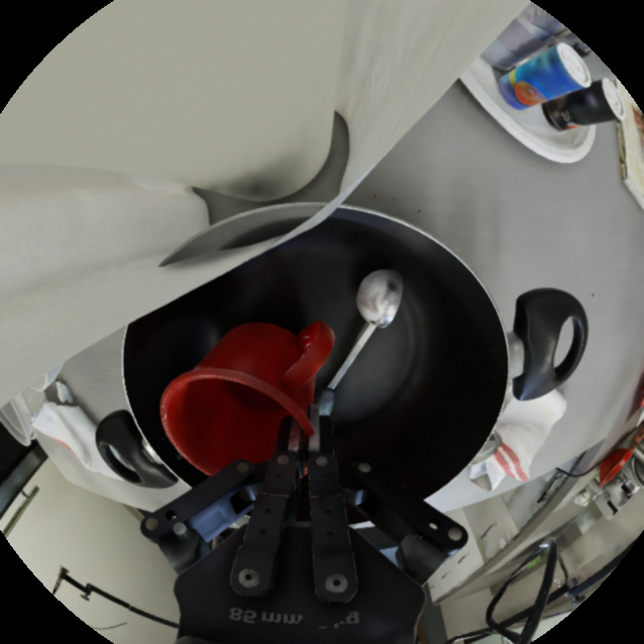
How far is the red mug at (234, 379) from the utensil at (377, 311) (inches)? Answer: 4.2 in.
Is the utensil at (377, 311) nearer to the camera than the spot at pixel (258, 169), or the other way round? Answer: The spot at pixel (258, 169).
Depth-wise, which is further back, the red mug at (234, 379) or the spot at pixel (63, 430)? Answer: The spot at pixel (63, 430).
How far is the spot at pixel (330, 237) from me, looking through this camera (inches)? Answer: 7.5 in.
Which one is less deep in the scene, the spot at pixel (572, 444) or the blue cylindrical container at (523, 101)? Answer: The blue cylindrical container at (523, 101).
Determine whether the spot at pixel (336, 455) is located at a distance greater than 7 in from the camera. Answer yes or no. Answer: Yes.
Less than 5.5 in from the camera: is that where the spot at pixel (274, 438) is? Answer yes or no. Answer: No.
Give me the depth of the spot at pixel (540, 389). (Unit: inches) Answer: 5.2 in.
